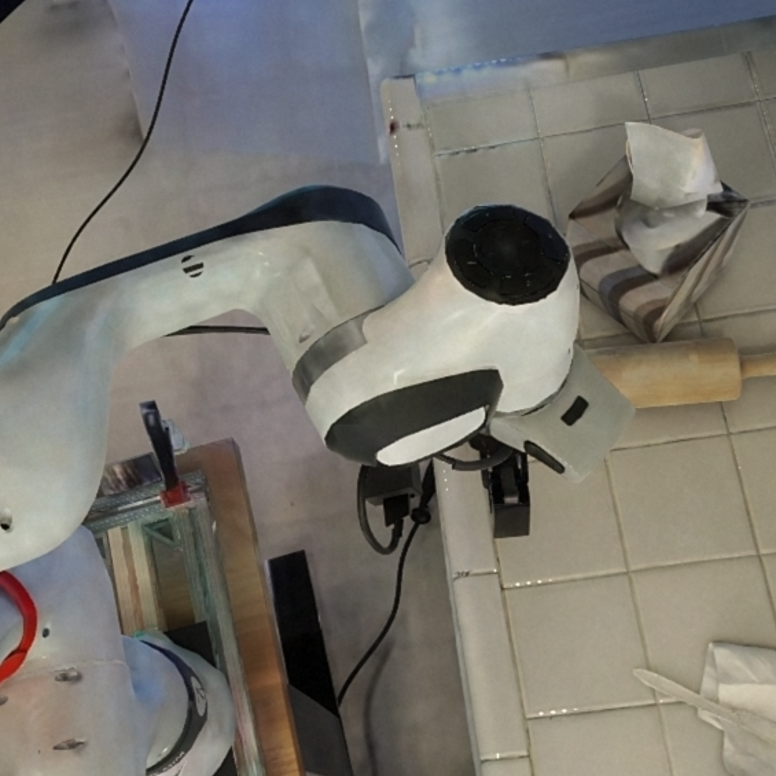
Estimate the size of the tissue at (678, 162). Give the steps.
True span ≈ 6.9 cm
Endpoints: (629, 165), (712, 161)
Apparent span = √((712 − 629)² + (165 − 161)²) = 83 px
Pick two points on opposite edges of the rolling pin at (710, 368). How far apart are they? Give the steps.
True span ≈ 5.6 cm
Endpoints: (708, 338), (714, 400)
Apparent span = √((714 − 708)² + (400 − 338)²) = 62 px
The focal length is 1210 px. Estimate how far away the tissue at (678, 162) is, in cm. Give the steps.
Distance from the camera = focal length × true span / apparent span = 1210 × 6.9 / 83 = 100.6 cm
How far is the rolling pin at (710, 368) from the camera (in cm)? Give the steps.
Distance from the camera = focal length × true span / apparent span = 1210 × 5.6 / 62 = 109.3 cm
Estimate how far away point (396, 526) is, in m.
0.80
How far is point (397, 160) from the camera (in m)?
1.26
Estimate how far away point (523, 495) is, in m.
0.86
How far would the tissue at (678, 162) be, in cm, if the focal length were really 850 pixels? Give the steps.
Distance from the camera = focal length × true span / apparent span = 850 × 6.9 / 83 = 70.7 cm
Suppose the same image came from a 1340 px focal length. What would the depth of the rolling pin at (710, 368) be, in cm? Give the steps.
Distance from the camera = focal length × true span / apparent span = 1340 × 5.6 / 62 = 121.0 cm
